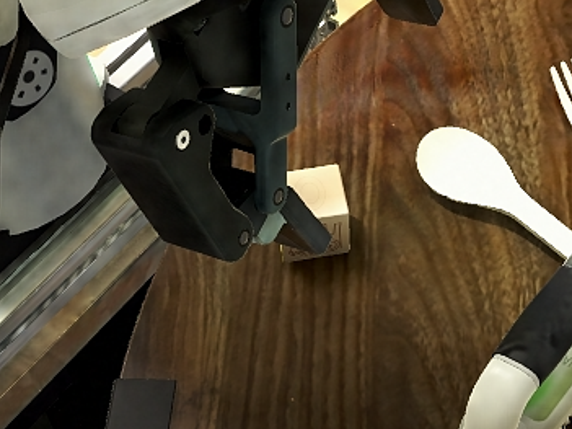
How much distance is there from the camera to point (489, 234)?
661mm

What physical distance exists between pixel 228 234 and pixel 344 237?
23.0 cm

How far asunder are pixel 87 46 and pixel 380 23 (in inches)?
17.77

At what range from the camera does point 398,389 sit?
616 mm

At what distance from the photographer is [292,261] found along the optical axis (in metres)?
0.663

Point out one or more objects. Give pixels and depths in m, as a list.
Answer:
- scrub brush (566, 333): 0.547 m

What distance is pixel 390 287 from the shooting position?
0.649 meters

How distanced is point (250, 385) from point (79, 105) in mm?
364

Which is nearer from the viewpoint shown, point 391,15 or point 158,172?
point 158,172

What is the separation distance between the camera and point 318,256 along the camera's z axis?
66.2 centimetres

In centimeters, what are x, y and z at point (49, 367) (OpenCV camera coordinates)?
(-15.6, 10.1, 97.0)

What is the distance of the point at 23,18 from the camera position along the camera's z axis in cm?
35.9

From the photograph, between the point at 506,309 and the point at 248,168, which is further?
the point at 248,168

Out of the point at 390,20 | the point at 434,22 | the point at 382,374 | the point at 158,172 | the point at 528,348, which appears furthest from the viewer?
the point at 390,20

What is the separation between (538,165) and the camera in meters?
0.683

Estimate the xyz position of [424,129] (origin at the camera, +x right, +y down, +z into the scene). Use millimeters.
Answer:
(66, -41, 705)

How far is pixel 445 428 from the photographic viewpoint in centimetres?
60.2

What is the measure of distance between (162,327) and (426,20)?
0.691 feet
